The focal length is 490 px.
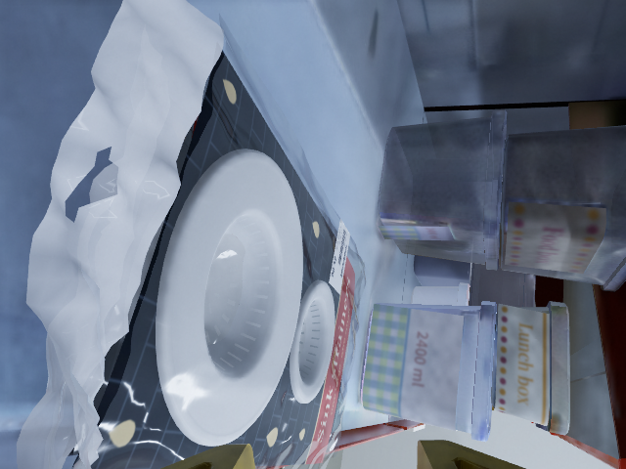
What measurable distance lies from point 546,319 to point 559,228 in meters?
0.095

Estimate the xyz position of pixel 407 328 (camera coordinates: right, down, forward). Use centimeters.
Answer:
(10.2, 10.2, 53.1)

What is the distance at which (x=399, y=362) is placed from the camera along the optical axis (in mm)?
524

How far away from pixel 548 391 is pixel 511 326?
0.069m

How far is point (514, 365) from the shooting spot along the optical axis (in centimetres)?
49.7

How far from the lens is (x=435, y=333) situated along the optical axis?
20.39 inches

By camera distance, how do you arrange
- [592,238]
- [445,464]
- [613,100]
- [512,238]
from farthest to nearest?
[613,100] > [512,238] > [592,238] > [445,464]

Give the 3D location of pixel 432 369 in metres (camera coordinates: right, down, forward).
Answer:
(0.124, 0.141, 0.508)

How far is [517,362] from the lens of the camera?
0.497 meters

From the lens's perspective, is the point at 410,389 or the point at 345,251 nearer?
the point at 345,251

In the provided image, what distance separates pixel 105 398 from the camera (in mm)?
123

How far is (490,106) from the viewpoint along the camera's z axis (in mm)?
788

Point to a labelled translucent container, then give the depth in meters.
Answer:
(533, 347), 0.496 meters

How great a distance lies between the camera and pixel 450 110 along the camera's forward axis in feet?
2.691

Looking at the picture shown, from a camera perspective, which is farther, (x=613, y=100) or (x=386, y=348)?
(x=613, y=100)

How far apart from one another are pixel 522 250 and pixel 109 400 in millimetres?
525

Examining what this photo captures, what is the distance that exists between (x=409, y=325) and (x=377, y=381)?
69mm

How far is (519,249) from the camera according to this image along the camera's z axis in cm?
56.0
